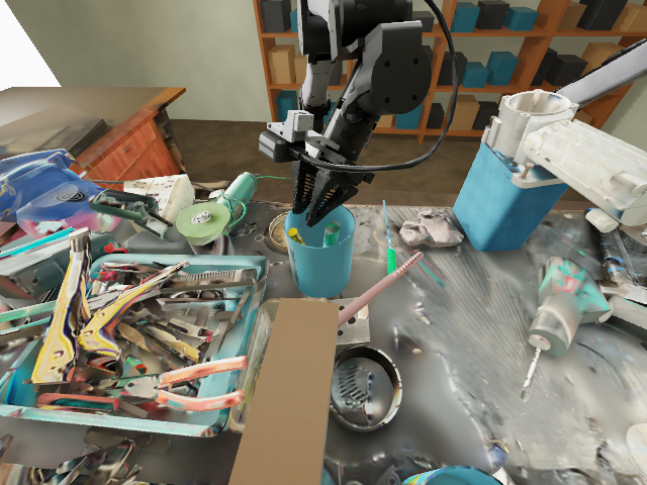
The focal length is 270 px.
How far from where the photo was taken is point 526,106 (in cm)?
46.9

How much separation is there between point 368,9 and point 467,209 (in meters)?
0.42

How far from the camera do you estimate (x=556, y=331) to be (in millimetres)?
372

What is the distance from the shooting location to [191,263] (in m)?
0.46

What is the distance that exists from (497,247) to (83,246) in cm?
69.3

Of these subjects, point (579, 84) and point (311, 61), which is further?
point (579, 84)

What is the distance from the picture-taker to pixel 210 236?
49.1 cm

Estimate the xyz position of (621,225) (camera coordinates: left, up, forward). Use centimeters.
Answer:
(-59.9, 3.4, 54.9)

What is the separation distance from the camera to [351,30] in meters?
0.29

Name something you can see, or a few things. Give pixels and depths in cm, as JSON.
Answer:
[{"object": "green angle grinder", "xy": [208, 217], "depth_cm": 49.0}, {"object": "tools", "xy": [223, 316], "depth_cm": 42.9}, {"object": "cordless drill", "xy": [558, 280], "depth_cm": 43.7}, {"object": "brass coloured snips", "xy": [60, 356], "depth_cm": 34.3}]

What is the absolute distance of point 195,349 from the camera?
39.7 centimetres

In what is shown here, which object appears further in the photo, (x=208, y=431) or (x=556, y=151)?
(x=556, y=151)

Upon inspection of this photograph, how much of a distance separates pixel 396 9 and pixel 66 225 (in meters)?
0.66

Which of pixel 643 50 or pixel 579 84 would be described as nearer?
pixel 643 50

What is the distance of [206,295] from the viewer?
451 mm

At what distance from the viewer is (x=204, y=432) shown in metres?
0.29

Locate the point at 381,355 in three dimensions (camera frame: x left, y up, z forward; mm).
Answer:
(-79, -154, 373)

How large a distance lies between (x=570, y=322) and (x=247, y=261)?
486mm
